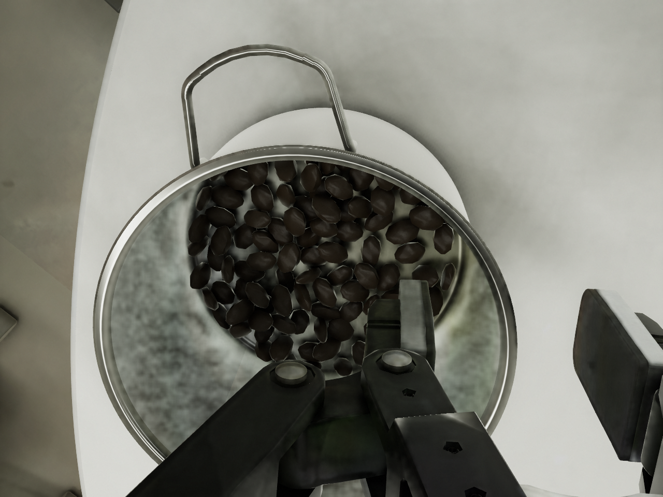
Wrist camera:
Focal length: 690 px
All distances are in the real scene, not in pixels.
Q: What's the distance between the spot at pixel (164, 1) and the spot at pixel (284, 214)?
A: About 70 millimeters
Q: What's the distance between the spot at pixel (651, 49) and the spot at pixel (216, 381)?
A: About 156 millimeters
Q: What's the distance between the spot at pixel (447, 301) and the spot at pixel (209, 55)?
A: About 105 millimeters
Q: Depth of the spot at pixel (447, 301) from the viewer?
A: About 220 millimeters
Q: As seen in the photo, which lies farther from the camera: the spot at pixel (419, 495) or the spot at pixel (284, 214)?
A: The spot at pixel (284, 214)
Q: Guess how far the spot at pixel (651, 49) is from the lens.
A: About 190 millimeters
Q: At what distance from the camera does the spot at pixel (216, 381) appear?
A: About 206 millimeters
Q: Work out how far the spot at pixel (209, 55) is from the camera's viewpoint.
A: About 200 millimeters
